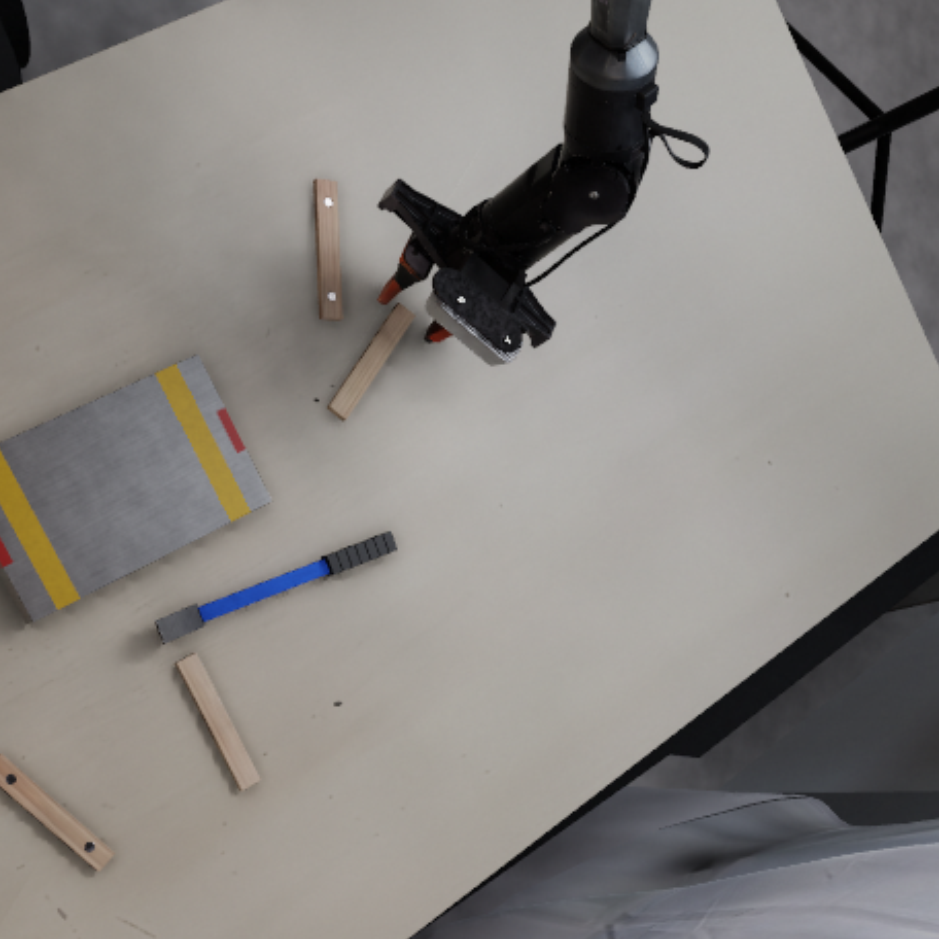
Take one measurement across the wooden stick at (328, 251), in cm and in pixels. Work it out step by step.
Actual size ≈ 11.1 cm
Edges: (325, 179), (331, 321)
Size in the image = √((331 − 325)² + (321 − 179)²) = 142 px
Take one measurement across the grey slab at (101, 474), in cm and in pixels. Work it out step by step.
Actual size ≈ 11.9 cm
Edges: (70, 412), (146, 563)
Size in the image = √((146 − 70)² + (563 − 412)²) = 169 px
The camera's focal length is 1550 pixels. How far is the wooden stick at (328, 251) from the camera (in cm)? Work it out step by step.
Depth = focal length × actual size / size in the image = 1550 × 11.1 / 142 = 121.2 cm
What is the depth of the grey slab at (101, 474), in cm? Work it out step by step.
Depth = focal length × actual size / size in the image = 1550 × 11.9 / 169 = 109.1 cm
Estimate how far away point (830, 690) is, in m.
2.426
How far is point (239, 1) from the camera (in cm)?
119.3
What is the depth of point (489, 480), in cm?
128.9
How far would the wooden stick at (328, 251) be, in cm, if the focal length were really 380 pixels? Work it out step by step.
Depth = focal length × actual size / size in the image = 380 × 11.1 / 142 = 29.7 cm
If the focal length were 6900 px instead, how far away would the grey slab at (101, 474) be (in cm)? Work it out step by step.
Depth = focal length × actual size / size in the image = 6900 × 11.9 / 169 = 485.9 cm
